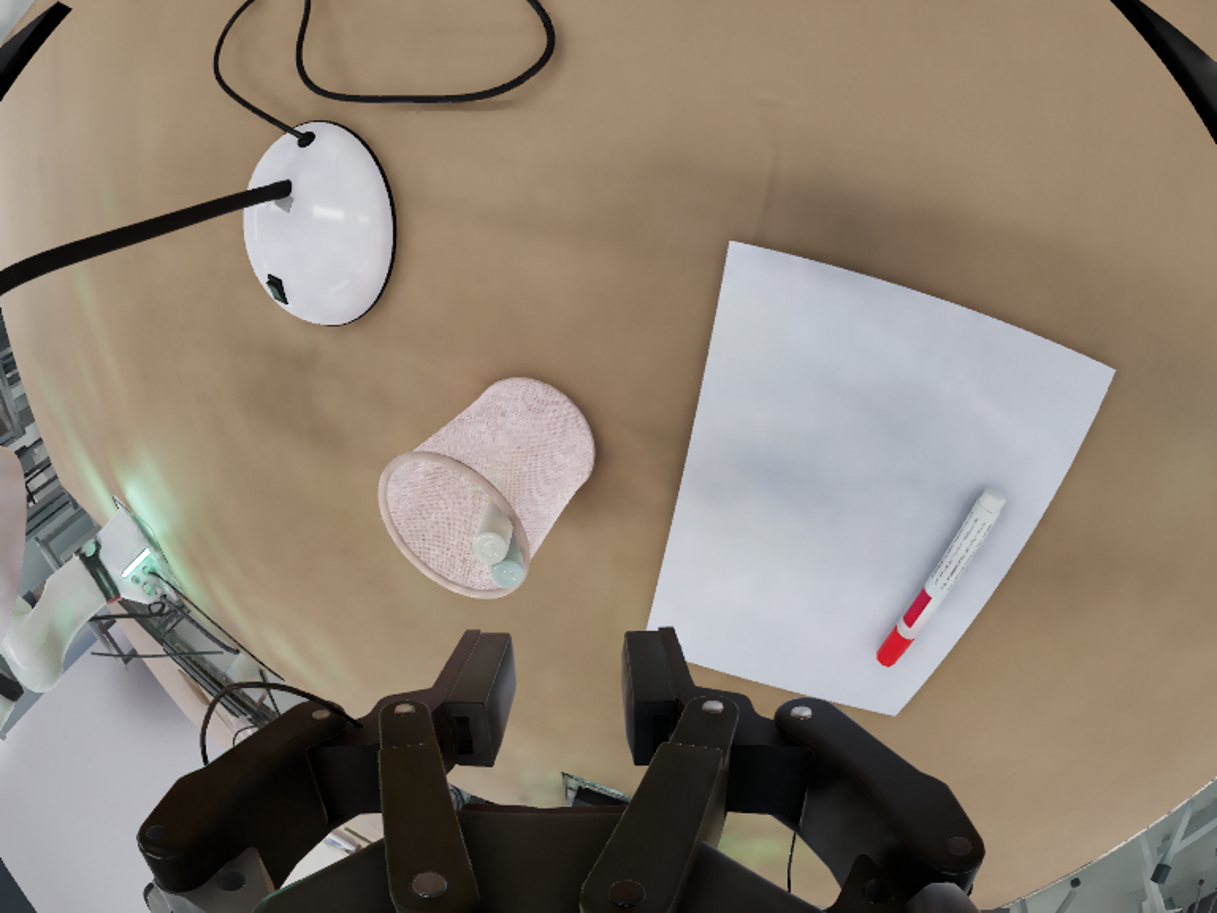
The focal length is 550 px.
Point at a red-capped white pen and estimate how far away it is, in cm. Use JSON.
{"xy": [935, 582], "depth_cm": 27.3}
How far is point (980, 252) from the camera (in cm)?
19.9
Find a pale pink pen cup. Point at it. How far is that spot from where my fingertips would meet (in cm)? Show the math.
Where the fingertips would meet: at (569, 656), depth ≈ 16.7 cm
Pale pink pen cup: at (556, 469), depth ≈ 28.2 cm
Ahead = object depth - fingertip depth = 28.2 - 16.7 = 11.5 cm
Right of the fingertips ≈ -1.4 cm
Down from the fingertips ≈ -5.7 cm
Distance = sqrt(ahead^2 + right^2 + down^2) = sqrt(11.5^2 + (-1.4)^2 + (-5.7)^2) = 12.9 cm
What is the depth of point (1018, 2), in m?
0.131
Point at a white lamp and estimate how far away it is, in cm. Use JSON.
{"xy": [319, 270], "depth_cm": 28.5}
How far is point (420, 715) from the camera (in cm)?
10.5
